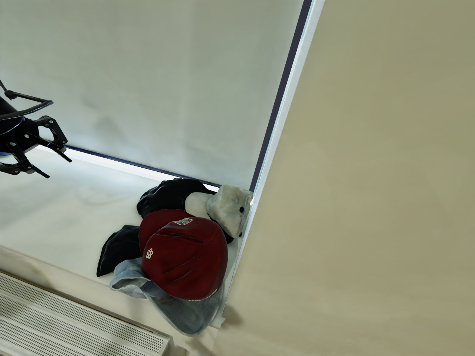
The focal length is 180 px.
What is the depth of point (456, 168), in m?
0.166
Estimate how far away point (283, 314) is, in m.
0.324
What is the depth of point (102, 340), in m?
0.432
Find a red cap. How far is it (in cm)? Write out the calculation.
Location: (206, 257)
Edges: (142, 255), (228, 255)
Size in pixels = 228 - 142 = 86 px
True size ~ 19.0 cm
Distance = focal length * true size / size in pixels = 180 * 19.0 / 86 = 39.8 cm
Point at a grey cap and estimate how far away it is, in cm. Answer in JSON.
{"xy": [231, 201], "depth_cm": 56.2}
